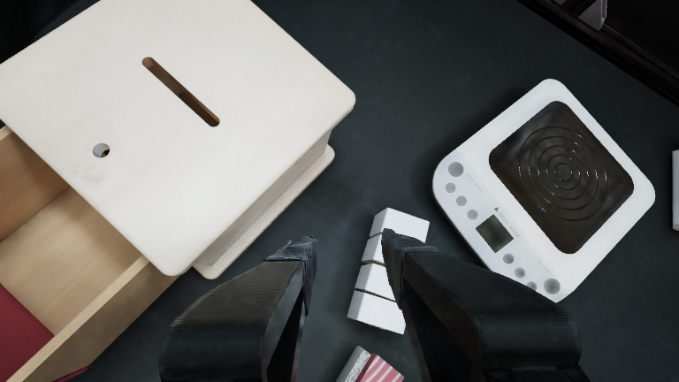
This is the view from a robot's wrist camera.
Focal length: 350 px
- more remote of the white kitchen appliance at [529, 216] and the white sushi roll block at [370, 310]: the white kitchen appliance
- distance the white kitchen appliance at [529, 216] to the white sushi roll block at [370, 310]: 162 millimetres
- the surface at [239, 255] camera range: 288 millimetres
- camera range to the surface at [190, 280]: 280 millimetres
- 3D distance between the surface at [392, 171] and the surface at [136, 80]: 216 millimetres
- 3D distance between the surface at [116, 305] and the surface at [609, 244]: 381 millimetres
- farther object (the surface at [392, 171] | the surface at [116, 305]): the surface at [392, 171]
